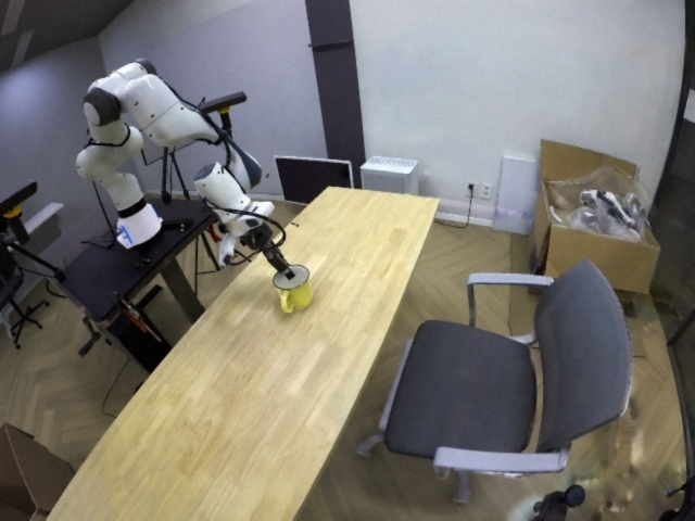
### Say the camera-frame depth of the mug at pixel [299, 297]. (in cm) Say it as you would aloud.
Seventy-five centimetres.

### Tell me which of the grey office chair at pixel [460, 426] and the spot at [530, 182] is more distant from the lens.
The spot at [530, 182].

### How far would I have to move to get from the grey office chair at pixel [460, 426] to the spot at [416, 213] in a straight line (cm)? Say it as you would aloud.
Seventy-five centimetres.

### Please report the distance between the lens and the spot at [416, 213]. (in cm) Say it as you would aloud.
One hundred ten centimetres.

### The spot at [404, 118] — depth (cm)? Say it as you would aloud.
One hundred ninety-three centimetres.

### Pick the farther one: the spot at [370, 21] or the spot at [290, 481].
The spot at [370, 21].

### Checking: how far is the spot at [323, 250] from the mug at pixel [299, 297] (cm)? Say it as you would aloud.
Twenty-six centimetres.

